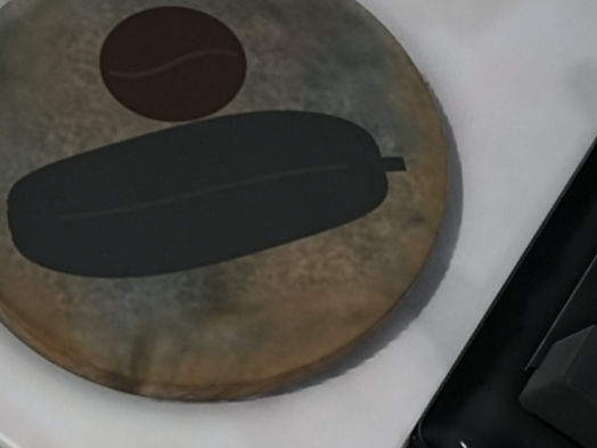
Kindly provide the distance between the coaster at pixel column 177, row 114 and the surface at column 386, row 107.
A) 3.0 cm
B) 4.2 cm
C) 2.1 cm
Answer: B)
Taking depth into account, what's the distance between the surface at column 155, row 160 and the surface at column 341, row 38?
A) 4.8 cm
B) 3.3 cm
Answer: A)
If you measured straight from the surface at column 316, row 33 to the surface at column 295, row 90 with a ruler, what would you get?
A) 5.4 cm
B) 10.3 cm
C) 2.8 cm
D) 1.4 cm
Answer: D)
So how far away from us is the surface at column 386, row 107 in this picture?
A) 28.9 cm
B) 84.9 cm
C) 49.5 cm
Answer: A)
Compute the depth of the coaster at pixel column 177, row 114 in camera coordinates.
A) 14.2 cm
B) 28.1 cm
Answer: B)
How much distance separates the camera from the surface at column 465, row 15?
A) 31.5 cm
B) 81.0 cm
C) 50.5 cm
Answer: A)
Give the depth of the surface at column 316, row 33 relative to the camera.
A) 45.5 cm
B) 19.0 cm
C) 29.4 cm
Answer: C)
what depth is the surface at column 341, row 38 at
A) 63.4 cm
B) 29.5 cm
C) 13.7 cm
D) 6.4 cm
Answer: B)
